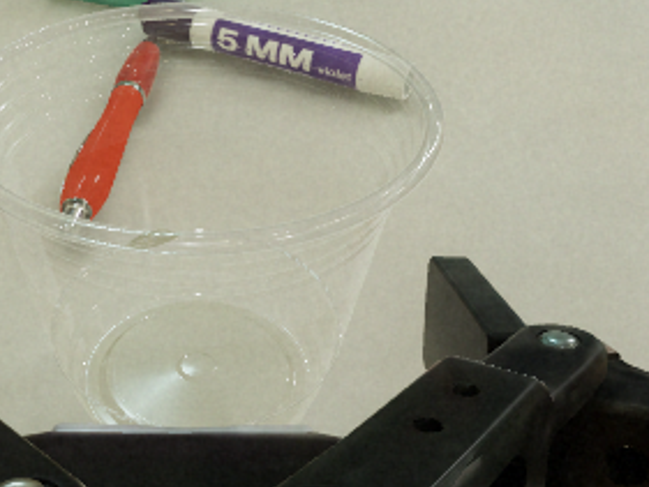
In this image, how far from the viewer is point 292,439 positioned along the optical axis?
0.098 metres

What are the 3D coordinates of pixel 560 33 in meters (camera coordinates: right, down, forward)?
(0.102, -0.093, 0.395)

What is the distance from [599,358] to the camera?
11.8 centimetres

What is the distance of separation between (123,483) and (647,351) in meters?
0.178

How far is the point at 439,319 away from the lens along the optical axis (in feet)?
0.514

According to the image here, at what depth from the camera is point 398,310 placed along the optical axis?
0.239 meters

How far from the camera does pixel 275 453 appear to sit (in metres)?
0.095

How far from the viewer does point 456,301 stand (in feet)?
0.480

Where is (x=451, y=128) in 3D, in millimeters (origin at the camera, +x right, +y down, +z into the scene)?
(45, -42, 320)

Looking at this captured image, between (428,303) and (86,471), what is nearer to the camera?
(86,471)

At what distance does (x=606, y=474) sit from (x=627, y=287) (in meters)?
0.144

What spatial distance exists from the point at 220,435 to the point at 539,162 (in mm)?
228

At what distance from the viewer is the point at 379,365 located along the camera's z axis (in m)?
0.221

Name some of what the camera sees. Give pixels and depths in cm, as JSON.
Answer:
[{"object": "clear cup", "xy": [234, 208], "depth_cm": 22.5}]

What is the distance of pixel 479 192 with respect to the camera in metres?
0.288

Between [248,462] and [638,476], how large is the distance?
55 mm
